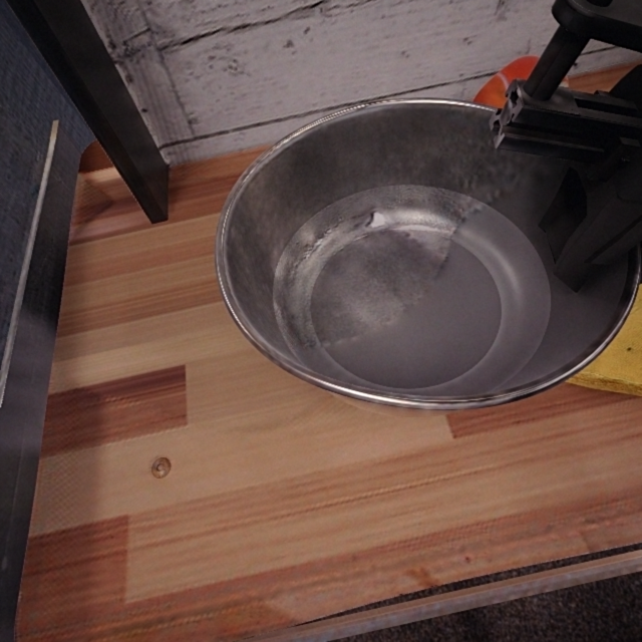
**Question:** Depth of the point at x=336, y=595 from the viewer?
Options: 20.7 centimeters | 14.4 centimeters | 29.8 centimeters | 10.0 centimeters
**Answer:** 14.4 centimeters

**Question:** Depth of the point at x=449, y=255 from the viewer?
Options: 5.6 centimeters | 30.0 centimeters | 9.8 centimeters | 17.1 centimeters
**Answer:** 17.1 centimeters

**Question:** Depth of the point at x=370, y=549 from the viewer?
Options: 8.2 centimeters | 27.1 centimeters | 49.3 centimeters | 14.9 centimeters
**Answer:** 14.9 centimeters

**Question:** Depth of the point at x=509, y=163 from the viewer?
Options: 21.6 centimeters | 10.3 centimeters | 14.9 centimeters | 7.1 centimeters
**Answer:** 14.9 centimeters

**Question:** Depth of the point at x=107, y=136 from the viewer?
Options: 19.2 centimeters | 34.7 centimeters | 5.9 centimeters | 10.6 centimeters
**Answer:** 19.2 centimeters

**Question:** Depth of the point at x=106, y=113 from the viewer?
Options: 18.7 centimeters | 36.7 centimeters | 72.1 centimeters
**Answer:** 18.7 centimeters

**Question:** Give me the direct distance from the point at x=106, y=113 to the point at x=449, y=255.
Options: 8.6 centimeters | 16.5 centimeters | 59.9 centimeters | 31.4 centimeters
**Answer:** 16.5 centimeters

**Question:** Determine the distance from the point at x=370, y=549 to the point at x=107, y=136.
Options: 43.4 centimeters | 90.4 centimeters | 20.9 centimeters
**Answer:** 20.9 centimeters

